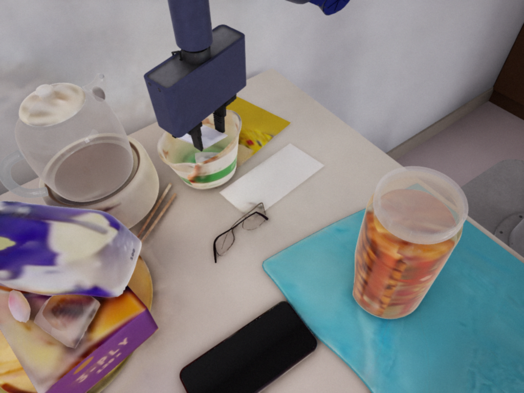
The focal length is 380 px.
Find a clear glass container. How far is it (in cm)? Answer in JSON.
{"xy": [94, 140], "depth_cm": 50.1}
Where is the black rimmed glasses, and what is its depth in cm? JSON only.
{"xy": [226, 241], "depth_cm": 60.3}
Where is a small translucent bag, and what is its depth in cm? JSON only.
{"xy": [62, 317], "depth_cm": 42.8}
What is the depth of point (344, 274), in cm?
55.4
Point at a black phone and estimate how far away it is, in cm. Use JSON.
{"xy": [246, 371], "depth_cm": 47.3}
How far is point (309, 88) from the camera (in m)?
1.054
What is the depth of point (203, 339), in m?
0.515
